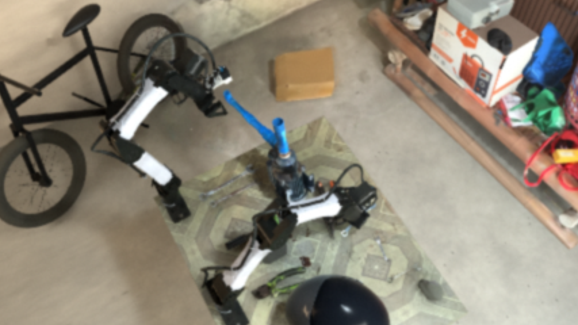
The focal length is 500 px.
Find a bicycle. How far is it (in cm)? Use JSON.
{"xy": [0, 203], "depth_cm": 237.9}
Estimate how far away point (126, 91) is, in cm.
281.7
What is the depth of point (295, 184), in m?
1.692
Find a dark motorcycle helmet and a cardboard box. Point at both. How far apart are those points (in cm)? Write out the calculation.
Dark motorcycle helmet: pixel (351, 308), depth: about 135.5 cm
Cardboard box: pixel (318, 73), depth: about 310.9 cm
Offset in the image plane: about 111.3 cm
Depth offset = 310.9 - 135.5 = 175.4 cm
Straight-line distance = sqrt(offset in the image plane^2 + depth offset^2) = sqrt(111.3^2 + 175.4^2) = 207.7 cm
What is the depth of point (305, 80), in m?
3.080
